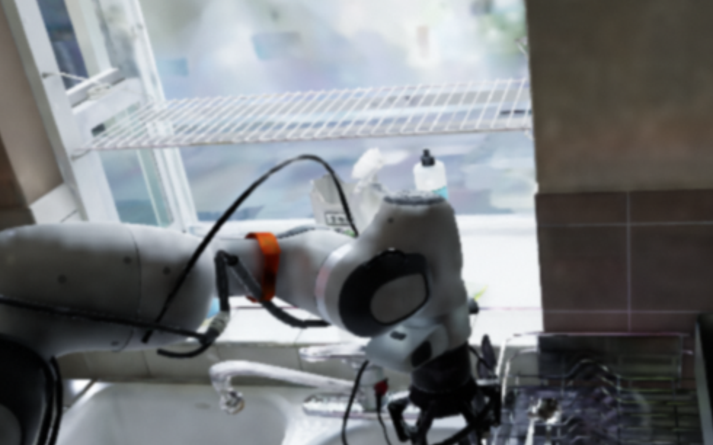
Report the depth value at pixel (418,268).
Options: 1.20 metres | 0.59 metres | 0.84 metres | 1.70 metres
0.84 metres
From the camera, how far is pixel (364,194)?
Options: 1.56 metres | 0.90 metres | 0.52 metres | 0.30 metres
1.56 metres
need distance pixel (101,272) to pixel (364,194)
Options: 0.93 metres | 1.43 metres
0.93 metres
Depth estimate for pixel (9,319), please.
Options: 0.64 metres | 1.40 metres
0.64 metres
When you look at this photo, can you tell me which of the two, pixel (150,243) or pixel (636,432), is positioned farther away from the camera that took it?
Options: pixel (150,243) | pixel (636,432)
pixel (636,432)
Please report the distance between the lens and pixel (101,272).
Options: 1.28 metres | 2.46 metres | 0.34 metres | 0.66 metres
0.66 metres
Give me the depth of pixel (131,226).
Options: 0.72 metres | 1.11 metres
0.72 metres
